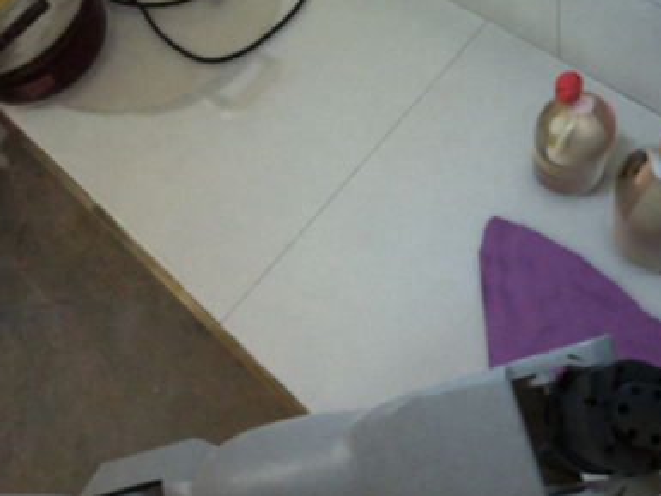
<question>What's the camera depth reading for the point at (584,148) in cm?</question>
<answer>77.7 centimetres</answer>
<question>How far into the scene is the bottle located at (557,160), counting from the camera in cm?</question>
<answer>81.0 centimetres</answer>
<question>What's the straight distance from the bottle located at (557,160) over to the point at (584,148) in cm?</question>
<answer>4.0 centimetres</answer>
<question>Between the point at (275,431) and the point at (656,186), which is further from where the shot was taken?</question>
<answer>The point at (656,186)</answer>
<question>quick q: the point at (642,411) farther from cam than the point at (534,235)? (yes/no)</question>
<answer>No</answer>
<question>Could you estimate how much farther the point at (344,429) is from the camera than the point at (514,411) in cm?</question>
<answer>7.4 centimetres</answer>
